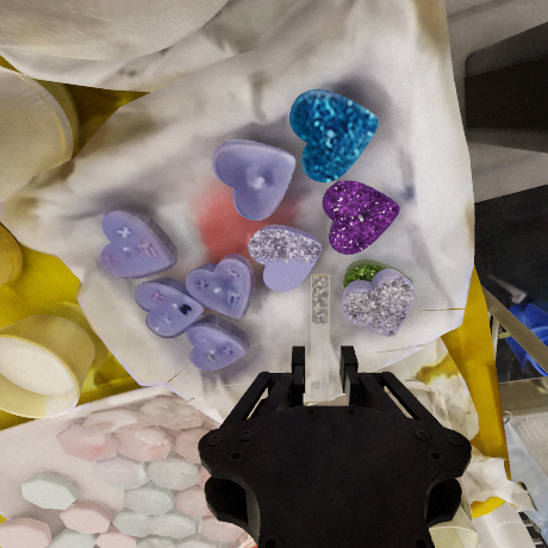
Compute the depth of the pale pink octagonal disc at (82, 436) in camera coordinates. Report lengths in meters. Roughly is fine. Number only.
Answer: 0.26
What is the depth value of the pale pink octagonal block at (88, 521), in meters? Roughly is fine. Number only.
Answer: 0.32
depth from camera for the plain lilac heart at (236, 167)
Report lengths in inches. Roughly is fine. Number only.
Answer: 6
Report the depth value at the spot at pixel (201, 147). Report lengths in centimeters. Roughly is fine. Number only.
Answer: 15
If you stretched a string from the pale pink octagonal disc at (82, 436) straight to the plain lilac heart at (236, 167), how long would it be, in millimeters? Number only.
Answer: 248
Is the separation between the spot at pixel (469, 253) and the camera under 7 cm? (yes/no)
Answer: no
